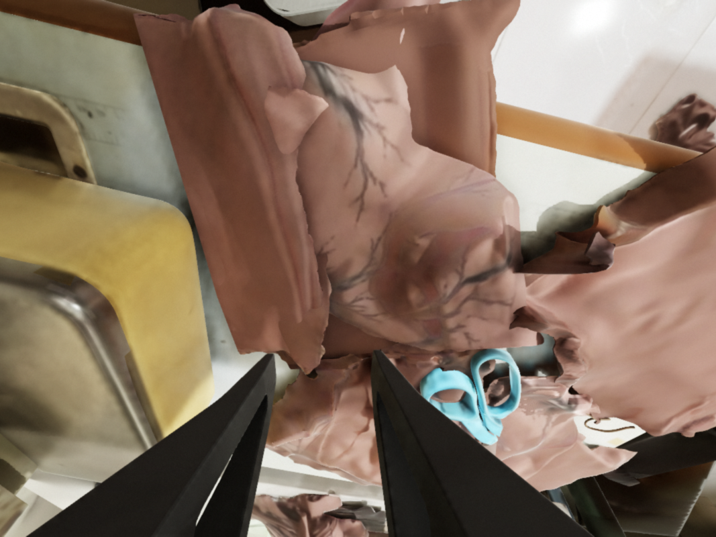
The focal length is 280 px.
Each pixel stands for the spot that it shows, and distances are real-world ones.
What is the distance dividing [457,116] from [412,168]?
2.8 cm

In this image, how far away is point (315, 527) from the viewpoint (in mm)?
486

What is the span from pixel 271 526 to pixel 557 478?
50.7 cm

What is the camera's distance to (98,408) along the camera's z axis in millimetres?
124

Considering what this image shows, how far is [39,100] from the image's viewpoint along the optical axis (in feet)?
0.408

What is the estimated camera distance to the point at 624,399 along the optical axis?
0.247 meters

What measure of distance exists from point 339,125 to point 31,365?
16.4cm

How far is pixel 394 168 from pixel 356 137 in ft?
0.080

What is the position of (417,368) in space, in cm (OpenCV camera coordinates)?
(4.4, 7.8, 22.4)

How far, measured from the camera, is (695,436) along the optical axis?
3.378 feet

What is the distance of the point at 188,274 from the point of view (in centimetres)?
15.7

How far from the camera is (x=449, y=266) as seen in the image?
0.161 meters

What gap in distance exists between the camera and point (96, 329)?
0.094 metres

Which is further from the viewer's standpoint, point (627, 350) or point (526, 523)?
point (627, 350)

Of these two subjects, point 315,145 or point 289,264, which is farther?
point 289,264

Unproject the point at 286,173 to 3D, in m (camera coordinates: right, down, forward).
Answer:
(-0.034, -0.044, 0.127)

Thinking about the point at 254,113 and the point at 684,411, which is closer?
the point at 254,113
